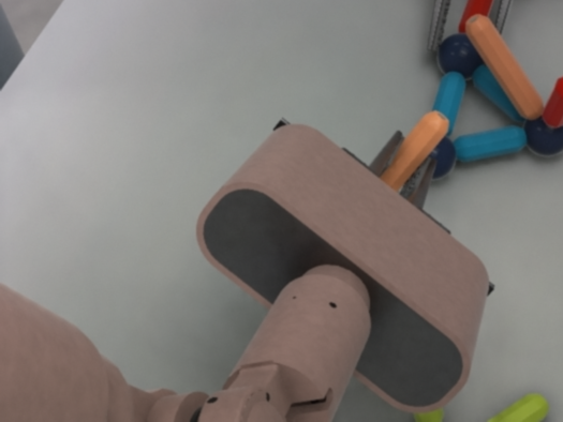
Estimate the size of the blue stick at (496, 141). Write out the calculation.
Real size ~ 4.9 cm
Endpoints: (455, 150), (526, 136)
Apparent size = sqrt((526 - 455)**2 + (150 - 136)**2) = 72 px
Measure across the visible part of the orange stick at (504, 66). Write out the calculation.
Real size ~ 1.8 cm
Endpoints: (493, 74), (515, 60)
Apparent size = sqrt((515 - 493)**2 + (74 - 60)**2) = 26 px
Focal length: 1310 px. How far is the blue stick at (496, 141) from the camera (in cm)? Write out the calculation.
Distance = focal length * real size / apparent size = 1310 * 4.9 / 72 = 89.2 cm
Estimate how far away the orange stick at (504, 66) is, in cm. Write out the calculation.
Distance = focal length * real size / apparent size = 1310 * 1.8 / 26 = 90.7 cm
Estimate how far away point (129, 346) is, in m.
0.855
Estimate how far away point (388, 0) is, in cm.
96.9
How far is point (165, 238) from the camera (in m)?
0.888
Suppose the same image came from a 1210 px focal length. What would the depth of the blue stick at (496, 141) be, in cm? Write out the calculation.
Distance = focal length * real size / apparent size = 1210 * 4.9 / 72 = 82.3 cm
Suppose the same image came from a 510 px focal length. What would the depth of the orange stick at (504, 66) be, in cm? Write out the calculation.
Distance = focal length * real size / apparent size = 510 * 1.8 / 26 = 35.3 cm
